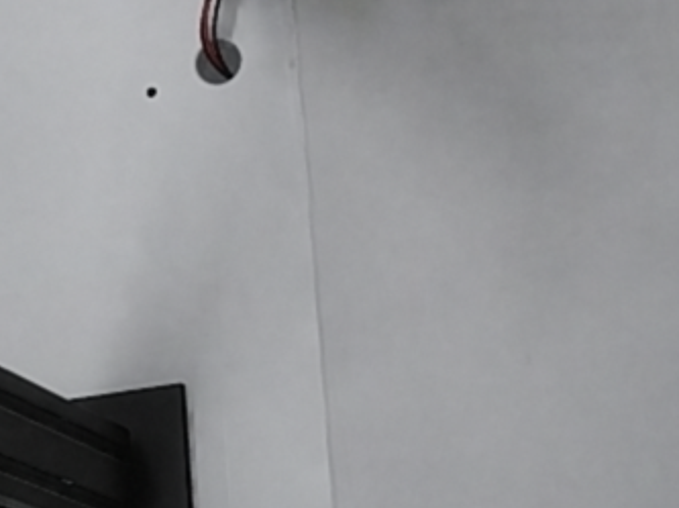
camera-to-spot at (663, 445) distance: 4.0 feet.
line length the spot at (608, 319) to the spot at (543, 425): 0.2 feet.
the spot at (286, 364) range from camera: 4.3 feet.
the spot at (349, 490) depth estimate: 4.1 feet.
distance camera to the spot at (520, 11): 4.2 feet.
